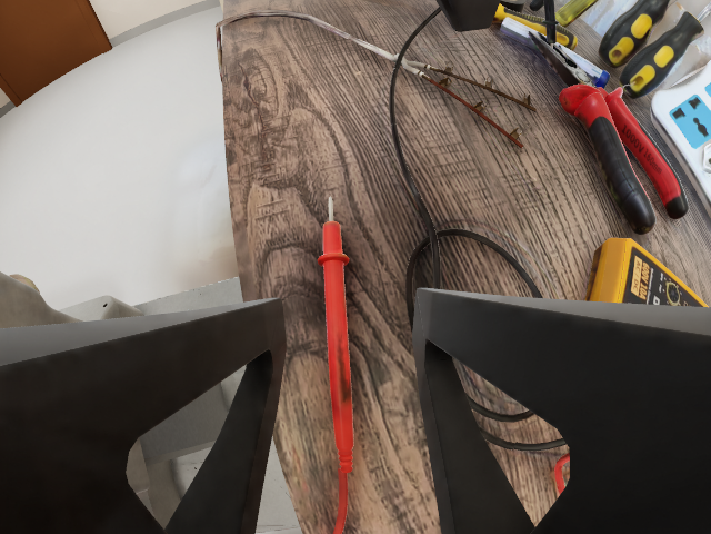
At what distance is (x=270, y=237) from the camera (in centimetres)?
13.7

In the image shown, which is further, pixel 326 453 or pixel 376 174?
pixel 376 174

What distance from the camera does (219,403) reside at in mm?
534

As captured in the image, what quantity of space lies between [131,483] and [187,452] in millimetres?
170

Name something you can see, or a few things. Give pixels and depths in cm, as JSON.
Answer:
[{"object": "pale wire", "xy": [219, 45], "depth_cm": 21.5}, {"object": "red multimeter probe", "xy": [344, 398], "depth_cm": 10.7}, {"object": "red pliers", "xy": [600, 124], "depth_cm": 14.3}, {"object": "black yellow screwdriver", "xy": [659, 56], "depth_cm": 14.1}]

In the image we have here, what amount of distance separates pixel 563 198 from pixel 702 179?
131 mm

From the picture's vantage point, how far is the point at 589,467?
0.017 metres

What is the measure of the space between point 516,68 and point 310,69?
13.9cm

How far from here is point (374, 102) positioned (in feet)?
0.547

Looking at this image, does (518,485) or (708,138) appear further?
(708,138)

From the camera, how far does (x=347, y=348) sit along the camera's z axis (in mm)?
115

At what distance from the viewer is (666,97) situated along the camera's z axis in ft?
0.488

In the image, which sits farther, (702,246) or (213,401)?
(213,401)

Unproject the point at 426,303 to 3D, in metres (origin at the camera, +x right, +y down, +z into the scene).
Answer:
(0.014, 0.007, 0.066)

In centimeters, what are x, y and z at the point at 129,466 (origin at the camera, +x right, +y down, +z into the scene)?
(-20.6, 18.2, 22.2)

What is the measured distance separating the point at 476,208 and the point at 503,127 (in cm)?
6.1

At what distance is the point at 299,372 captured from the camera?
117 millimetres

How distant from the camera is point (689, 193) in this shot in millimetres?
154
